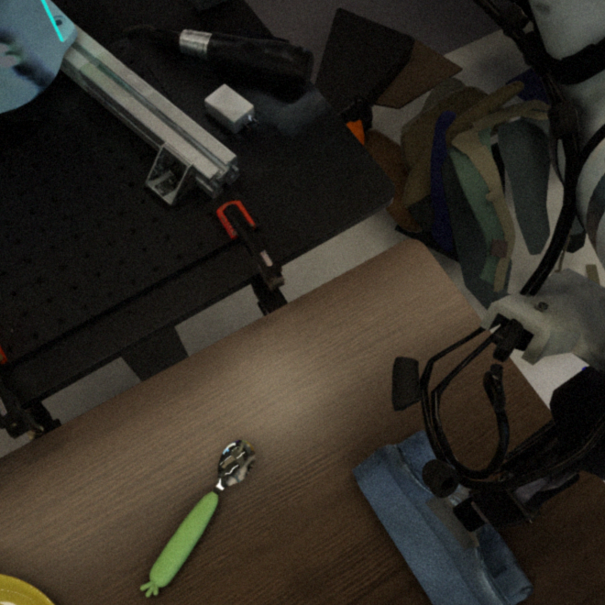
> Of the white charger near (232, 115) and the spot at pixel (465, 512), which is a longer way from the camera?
The white charger near (232, 115).
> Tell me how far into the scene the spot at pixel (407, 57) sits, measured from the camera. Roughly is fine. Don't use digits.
One hundred sixty-four centimetres.
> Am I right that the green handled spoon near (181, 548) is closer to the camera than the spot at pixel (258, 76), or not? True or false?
True.
